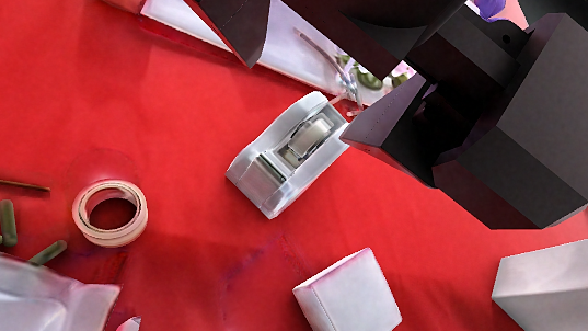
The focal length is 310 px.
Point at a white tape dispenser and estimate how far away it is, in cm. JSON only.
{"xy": [258, 164], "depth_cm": 20.6}
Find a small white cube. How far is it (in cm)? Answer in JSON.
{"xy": [354, 320], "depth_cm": 18.0}
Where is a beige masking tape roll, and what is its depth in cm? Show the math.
Pixel: (125, 234)
Edge pixels: (110, 178), (110, 247)
Size in pixels = 247 - 178 = 69 px
Real size ≈ 3.9 cm
Depth = focal length × real size / size in pixels = 310 × 3.9 / 69 = 17.5 cm
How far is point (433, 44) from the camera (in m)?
0.092
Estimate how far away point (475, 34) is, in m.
0.090
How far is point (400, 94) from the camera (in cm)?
13.0
